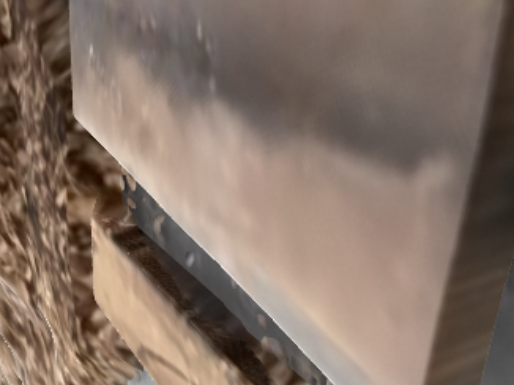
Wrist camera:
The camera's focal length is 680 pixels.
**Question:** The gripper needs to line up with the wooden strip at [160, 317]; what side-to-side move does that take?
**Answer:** Left by 1.4 centimeters.

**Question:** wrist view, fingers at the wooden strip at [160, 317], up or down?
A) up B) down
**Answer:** B)

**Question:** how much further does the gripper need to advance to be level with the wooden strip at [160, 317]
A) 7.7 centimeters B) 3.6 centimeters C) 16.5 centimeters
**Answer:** A)

